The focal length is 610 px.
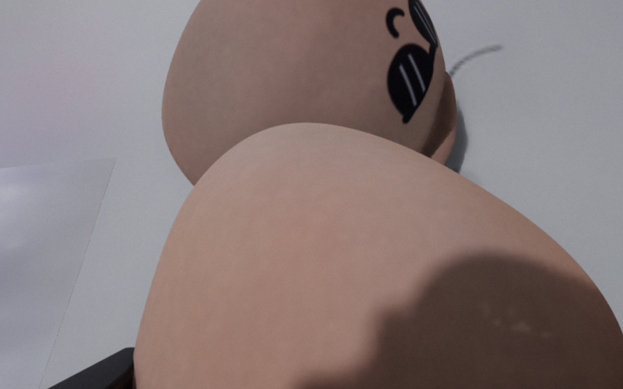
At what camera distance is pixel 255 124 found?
0.506 ft

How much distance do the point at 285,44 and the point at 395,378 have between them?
108 mm

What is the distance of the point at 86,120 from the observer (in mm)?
265

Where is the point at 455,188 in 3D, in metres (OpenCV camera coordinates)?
(0.019, -0.001, 0.080)

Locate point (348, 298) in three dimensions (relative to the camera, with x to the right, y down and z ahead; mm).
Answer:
(4, 12, 69)

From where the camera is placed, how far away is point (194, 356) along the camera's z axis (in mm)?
80

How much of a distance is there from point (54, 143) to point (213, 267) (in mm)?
203

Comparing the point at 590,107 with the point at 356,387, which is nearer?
the point at 356,387

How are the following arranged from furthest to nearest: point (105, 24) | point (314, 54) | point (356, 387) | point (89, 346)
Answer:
1. point (105, 24)
2. point (89, 346)
3. point (314, 54)
4. point (356, 387)

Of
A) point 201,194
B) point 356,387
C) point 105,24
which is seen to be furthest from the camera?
point 105,24

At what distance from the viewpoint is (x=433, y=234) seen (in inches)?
2.82

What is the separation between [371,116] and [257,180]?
84mm

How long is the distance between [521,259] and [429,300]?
0.047 feet

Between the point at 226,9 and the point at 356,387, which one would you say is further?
the point at 226,9

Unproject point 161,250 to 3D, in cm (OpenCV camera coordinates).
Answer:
(-5.1, 1.9, 20.9)

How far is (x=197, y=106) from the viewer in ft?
0.534

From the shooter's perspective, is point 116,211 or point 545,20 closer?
point 116,211

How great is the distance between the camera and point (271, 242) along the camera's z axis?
76mm

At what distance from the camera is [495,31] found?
26.6 cm

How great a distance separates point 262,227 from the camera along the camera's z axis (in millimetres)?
78

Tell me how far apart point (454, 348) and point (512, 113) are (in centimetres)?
18.1

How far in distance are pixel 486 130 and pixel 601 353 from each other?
0.163 m

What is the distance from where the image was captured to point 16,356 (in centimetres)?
18.8
